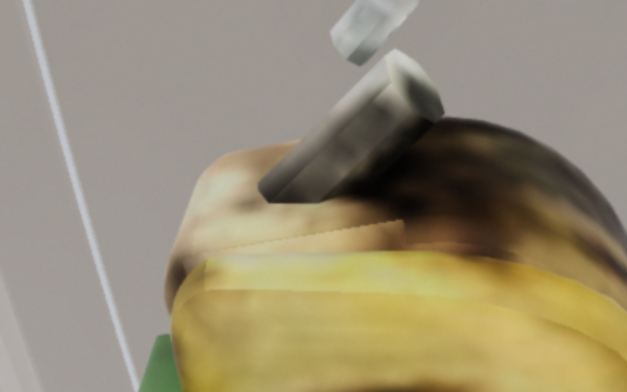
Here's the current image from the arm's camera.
Work out how far the point at <609, 309> is from the camera's viewpoint.
Answer:
5.4in.
The point at <497, 291>: less than 2.1in from camera?
Answer:
No.
What is the distance between the camera and the point at <408, 64>?
Answer:
5.7in.
Distance of the point at <549, 248> from the lens?
Answer:
5.4in.
What's the depth of the point at <188, 345> in this frame?
Answer:
5.4in.
